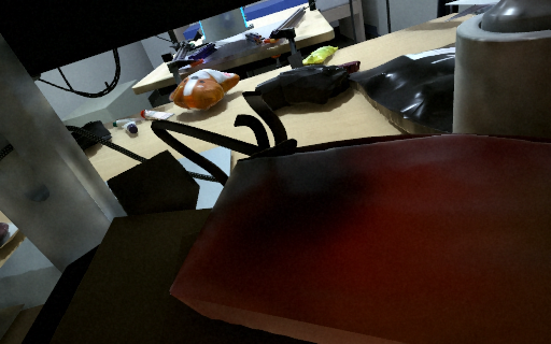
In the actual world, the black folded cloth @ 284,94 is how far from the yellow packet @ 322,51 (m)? 0.253
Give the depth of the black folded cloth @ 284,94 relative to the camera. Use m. 0.463
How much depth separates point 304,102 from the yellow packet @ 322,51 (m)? 0.182
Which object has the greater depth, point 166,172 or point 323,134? point 323,134
